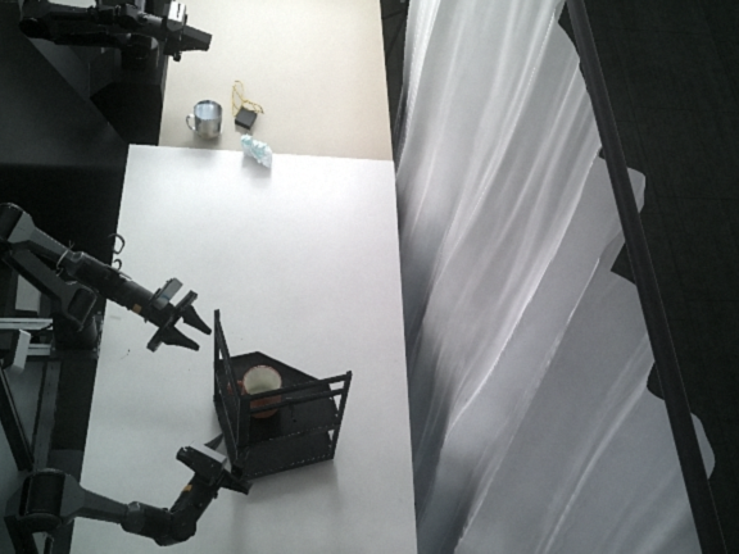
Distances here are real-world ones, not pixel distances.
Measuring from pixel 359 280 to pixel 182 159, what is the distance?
617 mm

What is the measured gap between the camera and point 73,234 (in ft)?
11.07

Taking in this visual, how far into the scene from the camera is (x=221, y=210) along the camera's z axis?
9.090 feet

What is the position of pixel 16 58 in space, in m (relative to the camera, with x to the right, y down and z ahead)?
(-1.138, -0.705, 3.351)

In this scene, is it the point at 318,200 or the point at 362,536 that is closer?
the point at 362,536

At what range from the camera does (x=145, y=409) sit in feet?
7.88

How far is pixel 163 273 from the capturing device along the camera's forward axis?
263.0 cm

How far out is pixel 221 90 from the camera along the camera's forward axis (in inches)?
119.50

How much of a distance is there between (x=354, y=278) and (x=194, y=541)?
0.81 metres

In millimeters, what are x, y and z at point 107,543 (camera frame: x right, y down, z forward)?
(-559, 568, 2210)

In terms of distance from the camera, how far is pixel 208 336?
2537mm

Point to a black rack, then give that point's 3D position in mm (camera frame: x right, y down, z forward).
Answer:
(293, 443), at (-177, 385, 2381)

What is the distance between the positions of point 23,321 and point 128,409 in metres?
0.35

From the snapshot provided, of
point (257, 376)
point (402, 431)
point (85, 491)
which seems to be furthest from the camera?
point (402, 431)

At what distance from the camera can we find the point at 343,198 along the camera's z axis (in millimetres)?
2849

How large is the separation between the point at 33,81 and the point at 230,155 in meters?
0.84

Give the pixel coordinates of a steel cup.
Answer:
(205, 123)

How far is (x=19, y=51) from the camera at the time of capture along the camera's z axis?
3.37m

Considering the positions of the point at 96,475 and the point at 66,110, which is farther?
the point at 66,110
